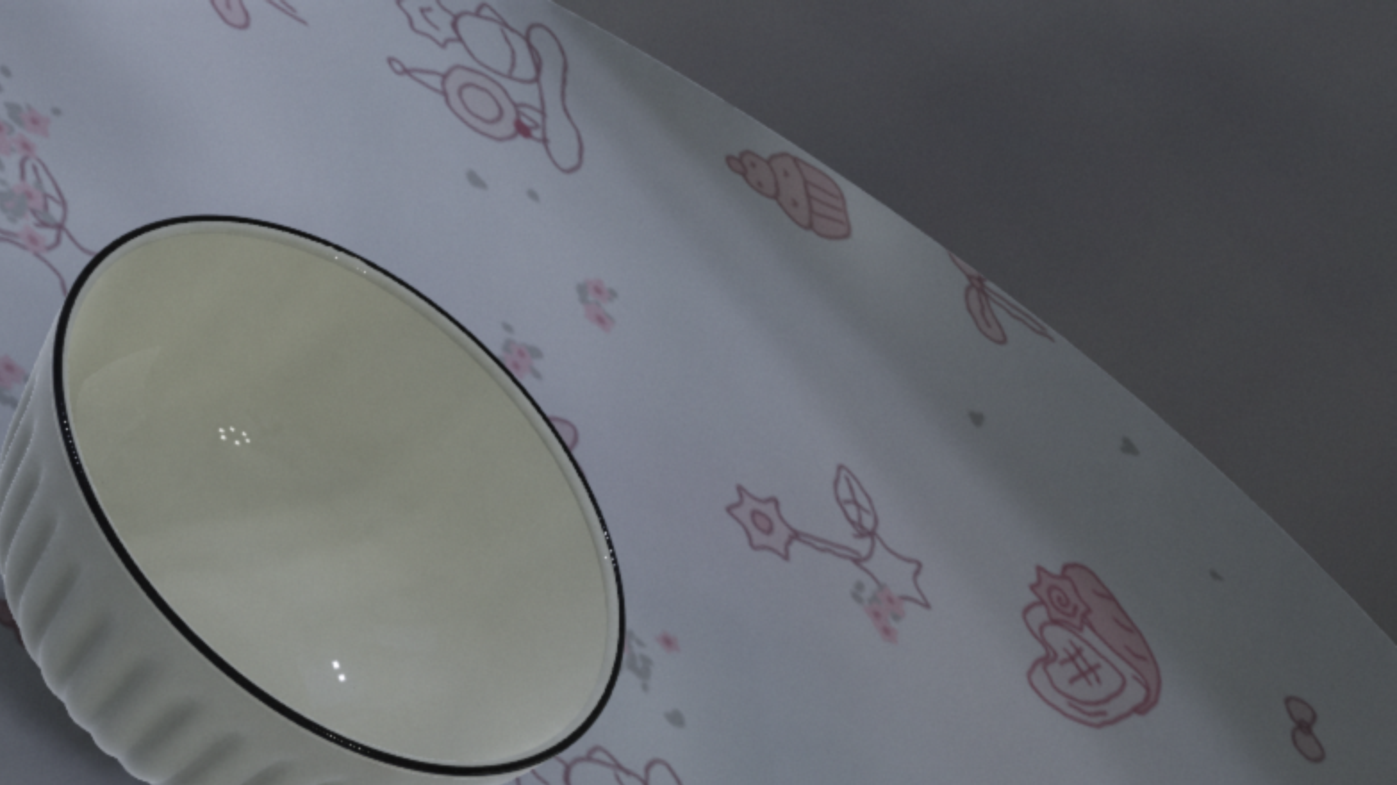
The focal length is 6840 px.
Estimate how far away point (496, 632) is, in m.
1.25
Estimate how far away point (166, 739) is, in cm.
117.7
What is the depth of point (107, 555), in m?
1.16
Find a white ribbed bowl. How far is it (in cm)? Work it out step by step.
Location: (247, 452)
Edge pixels: (17, 404), (608, 699)
Apparent span = √((608 − 17)² + (699 − 404)²) = 661 px
True span ≈ 11.9 cm
Depth = focal length × true span ÷ apparent span = 6840 × 11.9 ÷ 661 = 123.1 cm
